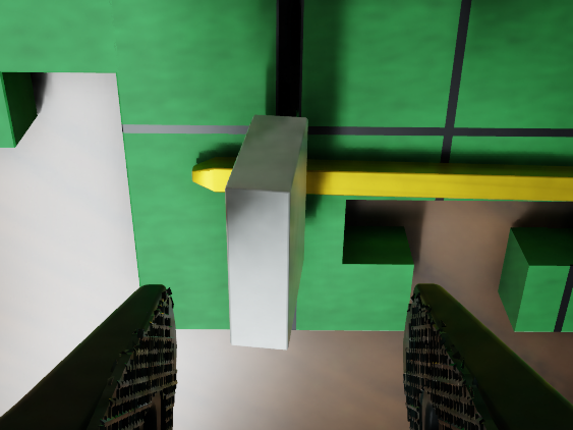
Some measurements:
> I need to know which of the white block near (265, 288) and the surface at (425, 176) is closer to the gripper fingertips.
The white block near (265, 288)
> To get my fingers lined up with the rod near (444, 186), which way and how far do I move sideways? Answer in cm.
Right 2.7 cm
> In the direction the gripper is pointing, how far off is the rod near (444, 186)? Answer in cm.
3.9 cm
